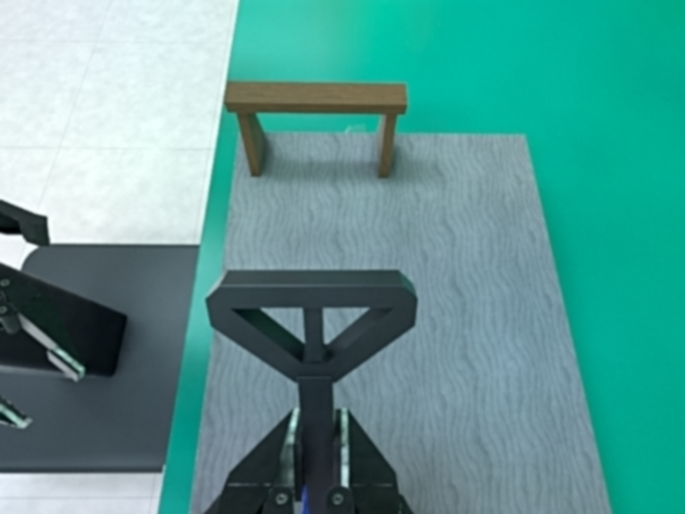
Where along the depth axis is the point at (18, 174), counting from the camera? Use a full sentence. The picture puts the point at (18, 174) at a depth of 1411 mm.
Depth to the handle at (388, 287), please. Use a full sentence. From the viewpoint of this photo, the handle at (388, 287) is 107 mm away.
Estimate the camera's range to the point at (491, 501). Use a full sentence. From the lens, the point at (491, 501) is about 269 mm away.
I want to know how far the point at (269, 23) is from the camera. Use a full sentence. In camera coordinates, the point at (269, 23) has a depth of 570 mm.
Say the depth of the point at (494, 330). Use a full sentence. The range from the camera to the point at (494, 330) is 316 mm.
